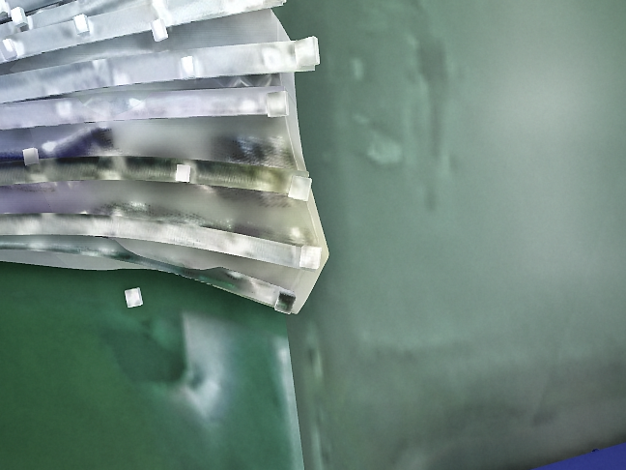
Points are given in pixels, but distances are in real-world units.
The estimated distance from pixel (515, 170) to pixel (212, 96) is 17 cm.
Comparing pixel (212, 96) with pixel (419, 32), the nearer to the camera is pixel (212, 96).
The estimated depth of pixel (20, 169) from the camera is 14 cm.
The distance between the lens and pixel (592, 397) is 23 cm.
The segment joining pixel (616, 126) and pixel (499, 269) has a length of 10 cm.
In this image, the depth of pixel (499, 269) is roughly 22 cm.
